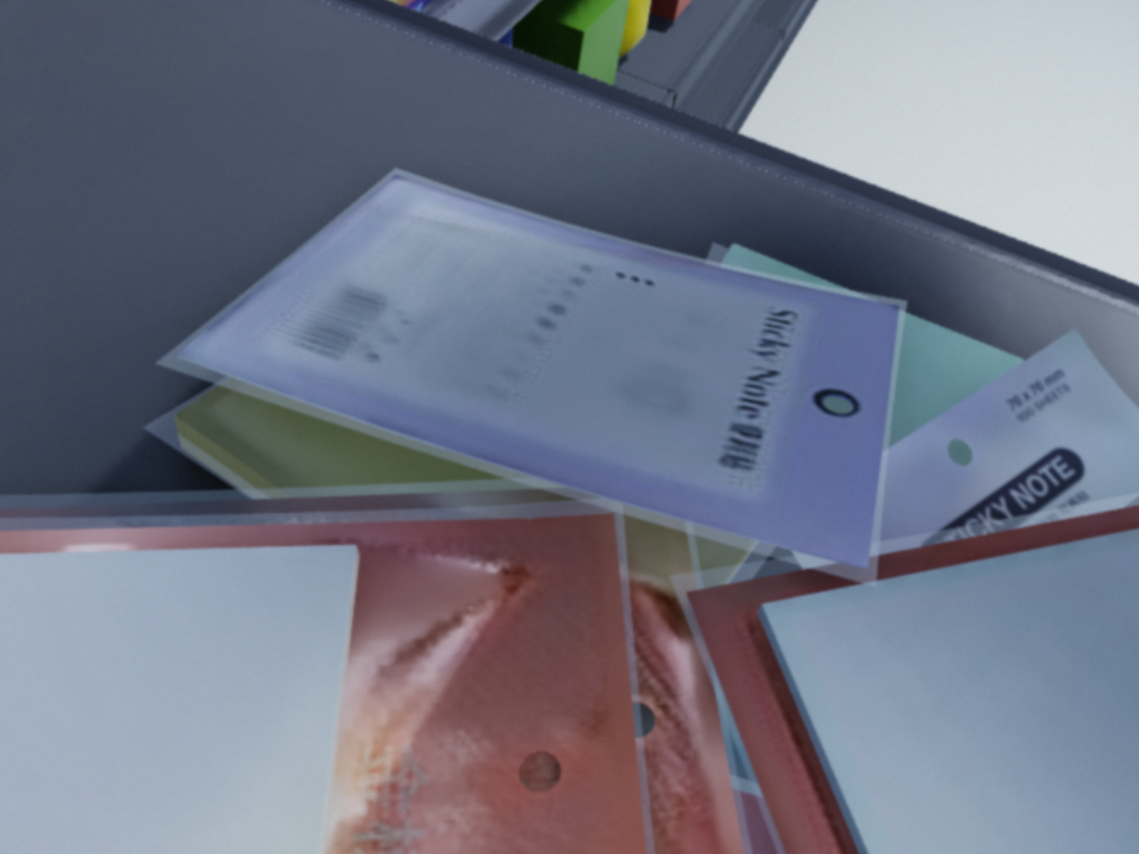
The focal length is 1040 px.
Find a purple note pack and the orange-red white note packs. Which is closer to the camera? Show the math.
Purple note pack: pixel (452, 285), depth ≈ 21.9 cm
Orange-red white note packs: pixel (140, 728), depth ≈ 14.1 cm
Compare the depths: 14.1 < 21.9
Closer to the camera: orange-red white note packs
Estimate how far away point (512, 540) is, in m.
0.170
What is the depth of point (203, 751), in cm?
13.9
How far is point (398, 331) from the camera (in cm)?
20.2
